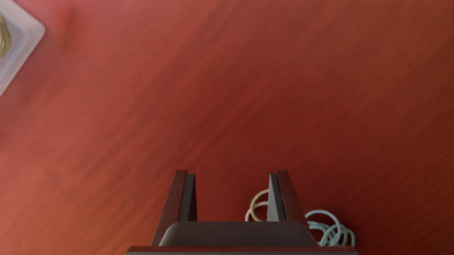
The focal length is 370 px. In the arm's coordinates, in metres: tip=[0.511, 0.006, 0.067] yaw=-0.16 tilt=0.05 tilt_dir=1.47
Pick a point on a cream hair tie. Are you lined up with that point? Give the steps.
Cream hair tie: at (255, 198)
Going straight down, the gripper lands at: (230, 151)
Gap right in the picture ≈ 0.013 m
Gap up in the picture ≈ -0.024 m
Picture right, in the arm's axes = (cos(yaw), sin(yaw)) = (cos(-0.16), sin(-0.16)) = (0.987, -0.159)
Picture up, in the arm's axes = (-sin(yaw), cos(yaw)) = (0.159, 0.987)
Move = gap right × picture right + gap up × picture up = 0.013 × (0.987, -0.159) + (-0.024) × (0.159, 0.987) = (0.009, -0.026) m
Goal = tip + move = (0.511, 0.006) + (0.009, -0.026) = (0.520, -0.020) m
Length of the move = √(0.009² + (-0.026)²) = 0.028 m
Lined up (within 0.02 m)? 0.028 ≥ 0.02, so no
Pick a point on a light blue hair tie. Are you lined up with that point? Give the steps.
Light blue hair tie: at (335, 220)
Going straight down, the gripper lands at: (230, 151)
Gap right in the picture ≈ 0.053 m
Gap up in the picture ≈ -0.036 m
Picture right, in the arm's axes = (cos(yaw), sin(yaw)) = (cos(-0.16), sin(-0.16)) = (0.987, -0.159)
Picture up, in the arm's axes = (-sin(yaw), cos(yaw)) = (0.159, 0.987)
Move = gap right × picture right + gap up × picture up = 0.053 × (0.987, -0.159) + (-0.036) × (0.159, 0.987) = (0.047, -0.044) m
Goal = tip + move = (0.511, 0.006) + (0.047, -0.044) = (0.558, -0.038) m
Length of the move = √(0.047² + (-0.044)²) = 0.064 m
Lined up (within 0.02 m)? 0.064 ≥ 0.02, so no
